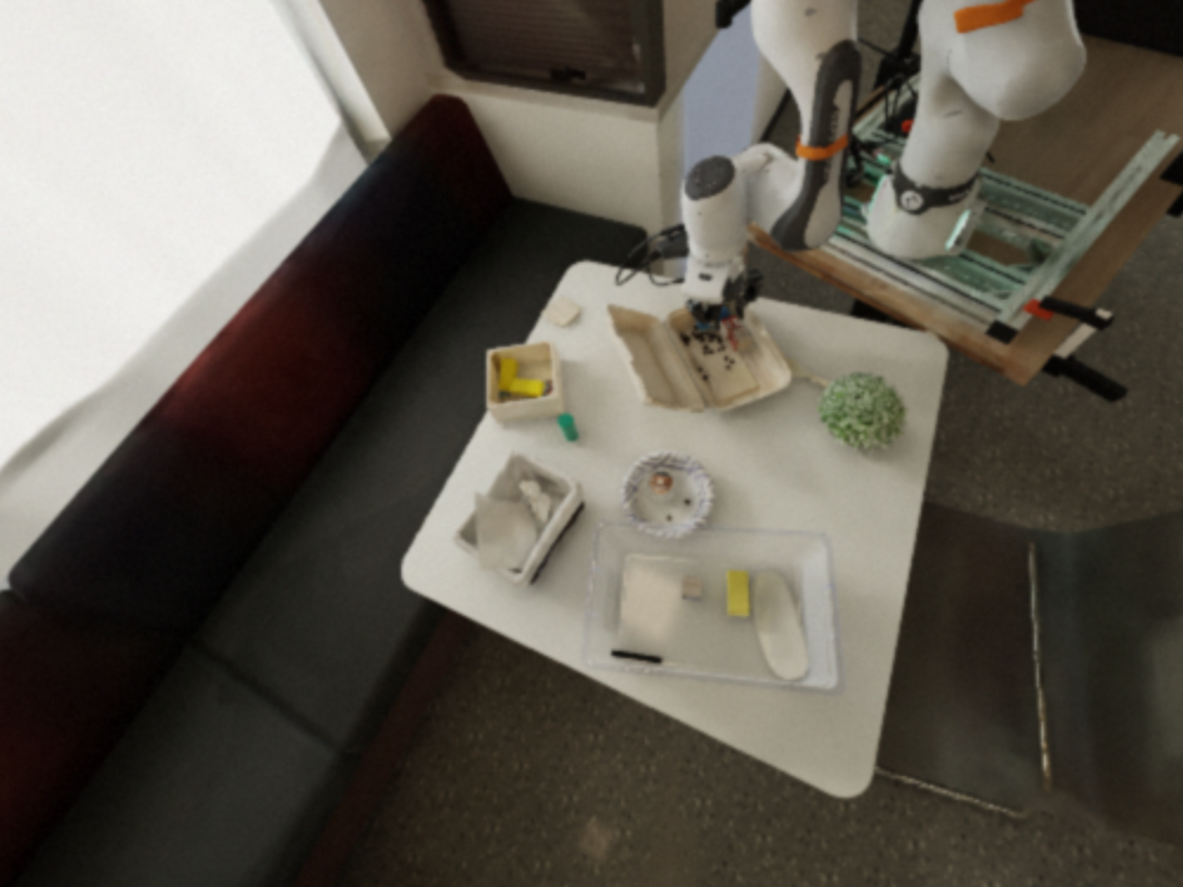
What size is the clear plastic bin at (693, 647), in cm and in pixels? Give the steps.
Physical span ≈ 32.8 cm
Edges: (588, 590), (837, 615)
Apparent span = √((837 − 588)² + (615 − 590)²) = 250 px
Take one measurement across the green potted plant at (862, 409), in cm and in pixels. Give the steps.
Physical span ≈ 11.5 cm
Edges: (851, 445), (874, 375)
Apparent span = √((874 − 851)² + (445 − 375)²) = 74 px
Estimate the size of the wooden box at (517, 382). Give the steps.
Physical span ≈ 14.7 cm
Edges: (486, 387), (561, 375)
Apparent span = √((561 − 486)² + (387 − 375)²) = 76 px
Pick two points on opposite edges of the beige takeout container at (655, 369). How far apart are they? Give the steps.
Physical span ≈ 29.4 cm
Edges: (623, 359), (783, 356)
Apparent span = √((783 − 623)² + (359 − 356)²) = 160 px
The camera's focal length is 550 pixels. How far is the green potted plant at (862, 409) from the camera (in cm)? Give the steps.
Depth = focal length × physical span / apparent span = 550 × 11.5 / 74 = 85.5 cm
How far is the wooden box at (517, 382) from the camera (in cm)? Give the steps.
Depth = focal length × physical span / apparent span = 550 × 14.7 / 76 = 106.4 cm
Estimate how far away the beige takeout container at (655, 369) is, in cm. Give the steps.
Depth = focal length × physical span / apparent span = 550 × 29.4 / 160 = 101.1 cm
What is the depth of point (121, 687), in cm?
113.1
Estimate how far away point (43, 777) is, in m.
1.051
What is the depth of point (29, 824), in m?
1.050
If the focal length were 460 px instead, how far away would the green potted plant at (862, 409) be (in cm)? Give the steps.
Depth = focal length × physical span / apparent span = 460 × 11.5 / 74 = 71.5 cm
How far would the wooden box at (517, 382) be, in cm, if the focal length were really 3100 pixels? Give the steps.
Depth = focal length × physical span / apparent span = 3100 × 14.7 / 76 = 599.6 cm
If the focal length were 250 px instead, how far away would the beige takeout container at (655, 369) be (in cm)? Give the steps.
Depth = focal length × physical span / apparent span = 250 × 29.4 / 160 = 45.9 cm
